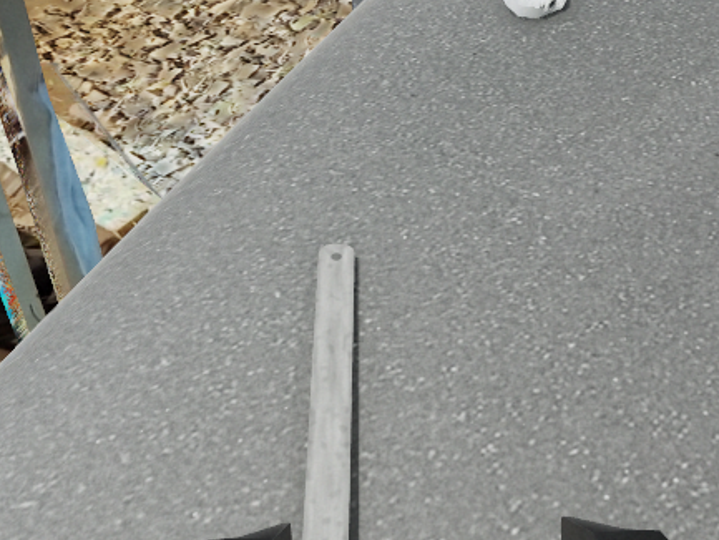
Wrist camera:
* **depth margin the long flat whitish strip at (336,359) over pixel (606,537):** 17.2 cm
* **depth diff pixel (528,14) - pixel (336,530):** 19.8 cm
* **depth to pixel (344,494):** 32.2 cm
* **farthest of pixel (615,530) and pixel (346,260):** pixel (346,260)
* **pixel (308,495) distance from lens:** 32.2 cm
